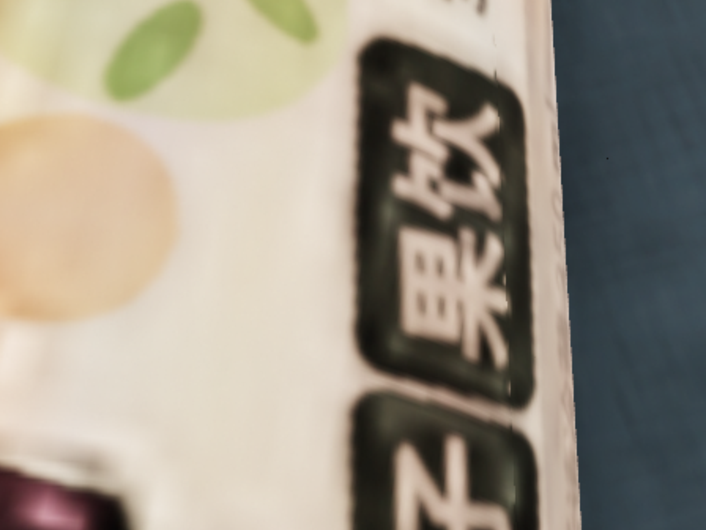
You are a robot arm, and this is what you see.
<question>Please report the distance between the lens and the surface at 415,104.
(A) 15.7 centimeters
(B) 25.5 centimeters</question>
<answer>(A)</answer>
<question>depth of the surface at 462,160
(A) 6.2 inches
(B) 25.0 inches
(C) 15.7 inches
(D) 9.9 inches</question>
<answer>(A)</answer>
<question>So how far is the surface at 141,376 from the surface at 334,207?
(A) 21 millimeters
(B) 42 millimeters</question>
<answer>(A)</answer>
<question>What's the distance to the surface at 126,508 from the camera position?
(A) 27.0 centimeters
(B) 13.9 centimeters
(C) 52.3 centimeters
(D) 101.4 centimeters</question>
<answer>(B)</answer>
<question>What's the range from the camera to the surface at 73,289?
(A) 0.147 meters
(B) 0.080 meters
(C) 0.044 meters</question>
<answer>(A)</answer>
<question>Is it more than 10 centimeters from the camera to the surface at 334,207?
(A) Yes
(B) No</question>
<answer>(A)</answer>
